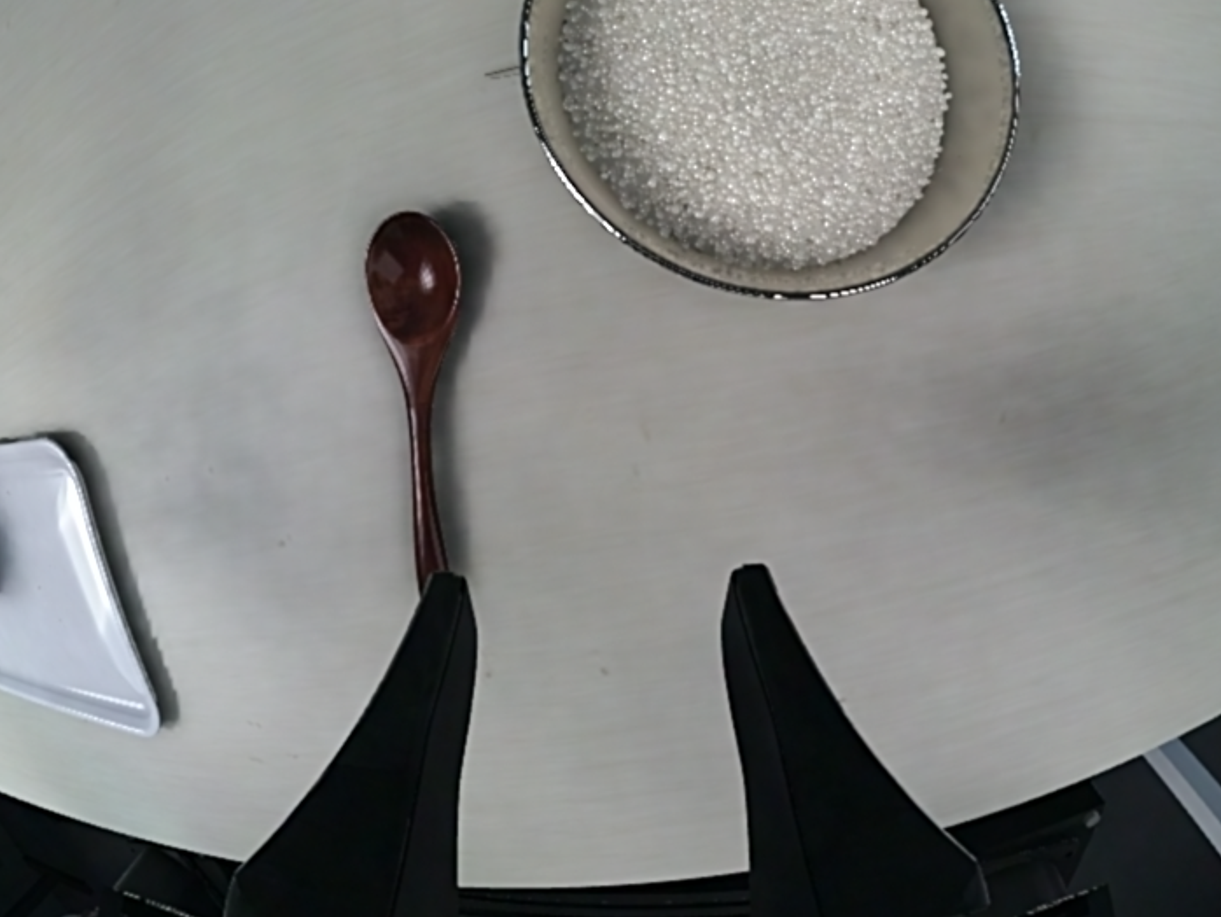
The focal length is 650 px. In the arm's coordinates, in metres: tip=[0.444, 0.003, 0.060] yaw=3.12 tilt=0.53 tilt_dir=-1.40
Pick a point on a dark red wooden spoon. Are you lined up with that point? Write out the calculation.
Dark red wooden spoon: pixel (425, 252)
Spot straight below the gripper: (638, 443)
Gap right in the image ≈ -0.079 m
Gap up in the image ≈ 0.072 m
Image right, in the arm's axes = (cos(yaw), sin(yaw)) = (cos(3.12), sin(3.12)) = (-1.000, 0.022)
Image up, in the arm's axes = (-sin(yaw), cos(yaw)) = (-0.022, -1.000)
Move = gap right × image right + gap up × image up = -0.079 × (-1.000, 0.022) + 0.072 × (-0.022, -1.000) = (0.077, -0.074) m
Target = tip + move = (0.444, 0.003) + (0.077, -0.074) = (0.521, -0.071) m
Distance to move = √(0.077² + (-0.074)²) = 0.107 m
Lined up (within 0.02 m)? 0.107 ≥ 0.02, so no
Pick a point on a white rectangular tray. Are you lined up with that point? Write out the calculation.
White rectangular tray: pixel (69, 660)
Spot straight below the gripper: (638, 443)
Gap right in the image ≈ -0.379 m
Gap up in the image ≈ -0.165 m
Image right, in the arm's axes = (cos(yaw), sin(yaw)) = (cos(3.12), sin(3.12)) = (-1.000, 0.022)
Image up, in the arm's axes = (-sin(yaw), cos(yaw)) = (-0.022, -1.000)
Move = gap right × image right + gap up × image up = -0.379 × (-1.000, 0.022) + (-0.165) × (-0.022, -1.000) = (0.383, 0.157) m
Target = tip + move = (0.444, 0.003) + (0.383, 0.157) = (0.827, 0.160) m
Distance to move = √(0.383² + 0.157²) = 0.414 m
Lined up (within 0.02 m)? 0.414 ≥ 0.02, so no
